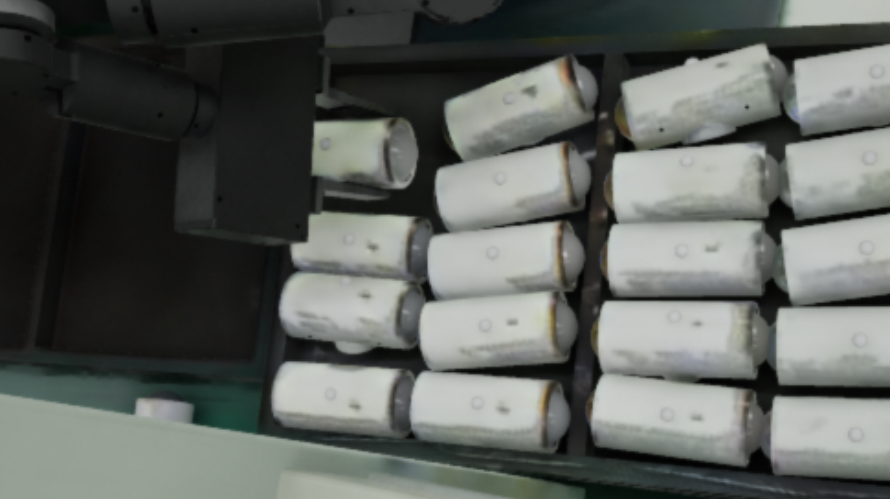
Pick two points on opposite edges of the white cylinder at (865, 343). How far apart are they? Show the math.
Physical span ~ 5.2 cm
Edges: (865, 306), (865, 386)
Span in the image = 386 - 306 = 80 px
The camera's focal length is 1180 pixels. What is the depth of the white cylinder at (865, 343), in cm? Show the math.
Depth = focal length * physical span / span in the image = 1180 * 5.2 / 80 = 76.7 cm
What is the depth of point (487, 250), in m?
0.868
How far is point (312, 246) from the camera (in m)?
0.931
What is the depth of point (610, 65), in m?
0.891
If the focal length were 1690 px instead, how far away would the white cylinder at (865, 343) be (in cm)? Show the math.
Depth = focal length * physical span / span in the image = 1690 * 5.2 / 80 = 109.8 cm
